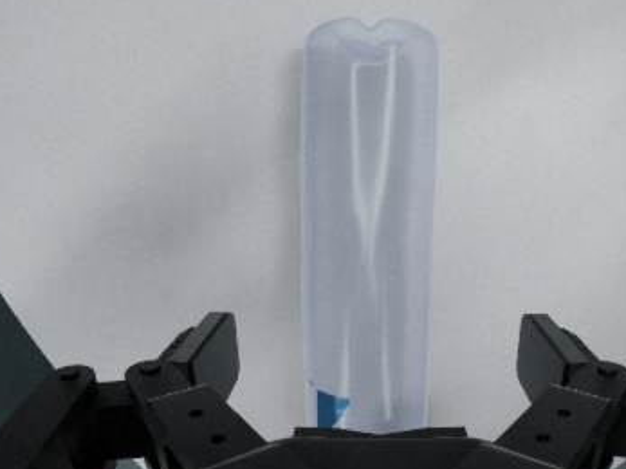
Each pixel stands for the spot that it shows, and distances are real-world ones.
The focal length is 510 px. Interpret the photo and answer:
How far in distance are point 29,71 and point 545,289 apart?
337 millimetres

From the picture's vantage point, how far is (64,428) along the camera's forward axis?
0.085m

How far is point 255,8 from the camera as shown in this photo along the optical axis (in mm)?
254

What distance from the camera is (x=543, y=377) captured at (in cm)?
11.6

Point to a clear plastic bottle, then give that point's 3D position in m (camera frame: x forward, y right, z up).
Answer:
[390,116], at (0.196, 0.030, 0.047)

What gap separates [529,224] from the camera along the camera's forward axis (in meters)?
0.256

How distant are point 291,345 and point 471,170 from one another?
139mm

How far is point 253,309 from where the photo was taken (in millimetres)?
281

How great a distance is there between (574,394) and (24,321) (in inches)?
13.06

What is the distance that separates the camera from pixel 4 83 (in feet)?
0.913

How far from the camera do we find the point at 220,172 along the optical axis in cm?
27.1

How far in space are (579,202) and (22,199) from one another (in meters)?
0.335

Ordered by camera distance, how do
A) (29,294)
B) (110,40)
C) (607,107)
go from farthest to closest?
(29,294)
(110,40)
(607,107)

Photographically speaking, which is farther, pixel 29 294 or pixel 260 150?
pixel 29 294

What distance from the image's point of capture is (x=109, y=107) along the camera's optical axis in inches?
10.72

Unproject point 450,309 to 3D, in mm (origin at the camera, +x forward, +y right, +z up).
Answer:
(268, 75, -41)

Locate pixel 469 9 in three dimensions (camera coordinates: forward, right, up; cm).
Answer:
(24.1, 8.0, 12.0)
